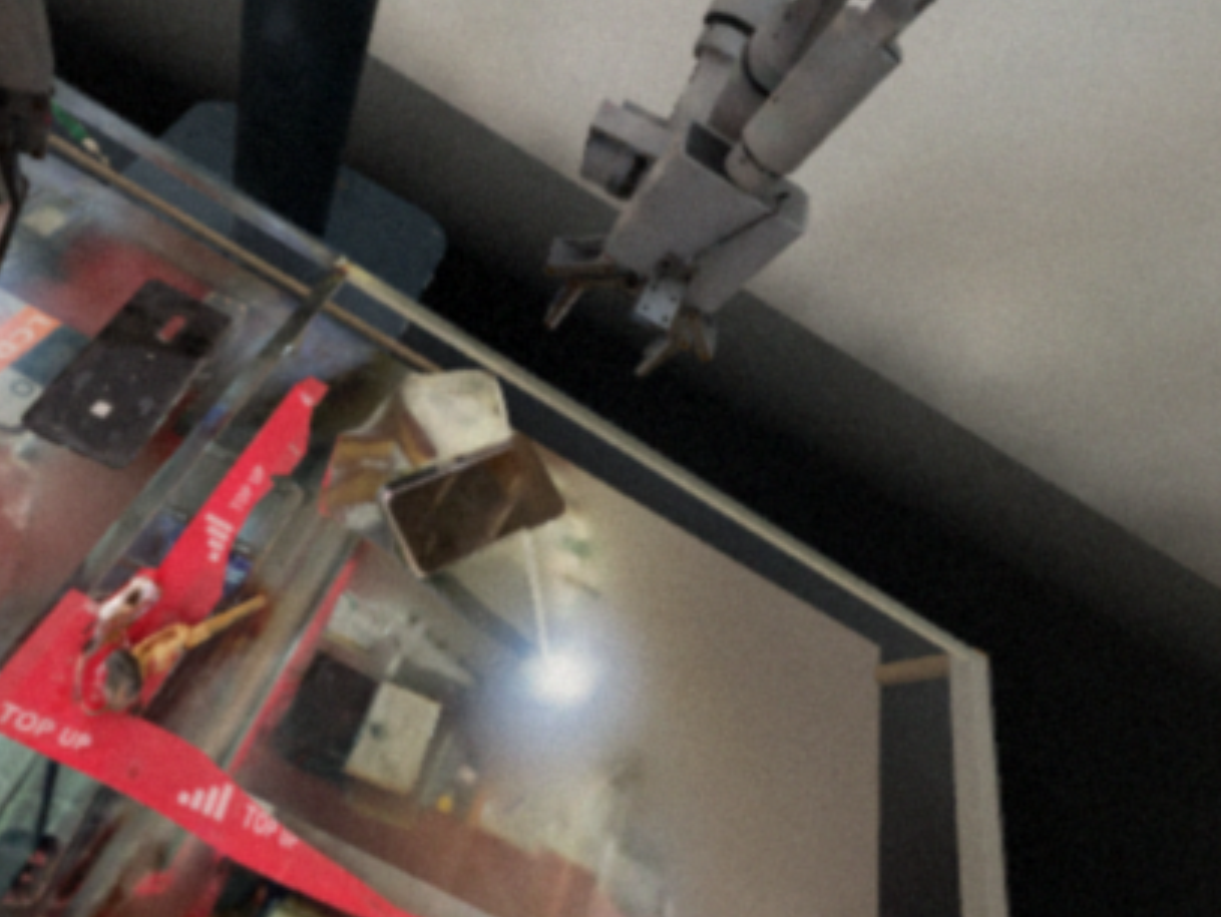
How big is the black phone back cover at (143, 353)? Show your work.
Actual size ≈ 16.0 cm
Edge pixels: (69, 448), (191, 294)
Size in pixels = √((191 - 69)² + (448 - 294)²) = 196 px
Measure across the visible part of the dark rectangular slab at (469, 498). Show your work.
Actual size ≈ 8.7 cm
Edge pixels: (451, 457), (490, 546)
Size in pixels = √((490 - 451)² + (546 - 457)²) = 97 px
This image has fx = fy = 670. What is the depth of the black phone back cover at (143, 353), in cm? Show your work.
Distance from the camera = focal length × actual size / size in pixels = 670 × 16.0 / 196 = 54.7 cm
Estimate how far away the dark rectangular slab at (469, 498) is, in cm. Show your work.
Distance from the camera = focal length × actual size / size in pixels = 670 × 8.7 / 97 = 60.1 cm
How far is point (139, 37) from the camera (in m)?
1.596
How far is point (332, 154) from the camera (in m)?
0.988
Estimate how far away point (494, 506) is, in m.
0.603
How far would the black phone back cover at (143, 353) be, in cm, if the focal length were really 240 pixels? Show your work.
Distance from the camera = focal length × actual size / size in pixels = 240 × 16.0 / 196 = 19.6 cm
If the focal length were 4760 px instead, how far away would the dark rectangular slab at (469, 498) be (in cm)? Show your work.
Distance from the camera = focal length × actual size / size in pixels = 4760 × 8.7 / 97 = 426.9 cm
